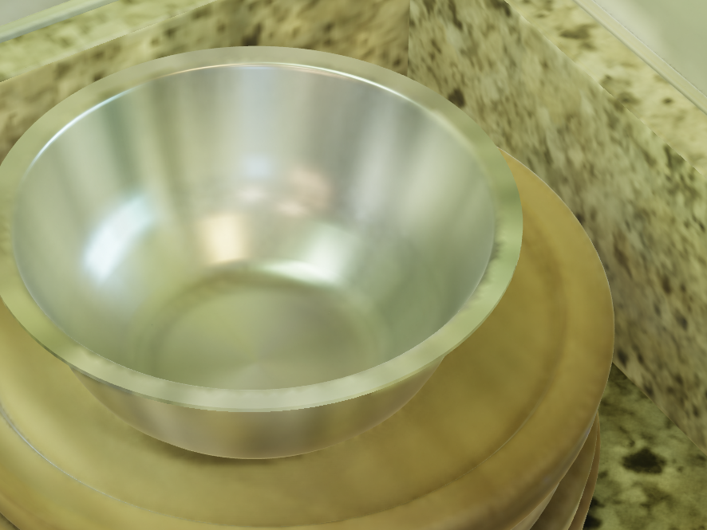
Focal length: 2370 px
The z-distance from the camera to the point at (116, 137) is 651 mm.
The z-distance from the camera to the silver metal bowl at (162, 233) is 667 mm.
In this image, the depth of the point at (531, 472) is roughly 616 mm.
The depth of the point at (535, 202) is 692 mm.
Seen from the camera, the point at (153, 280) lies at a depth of 663 mm.
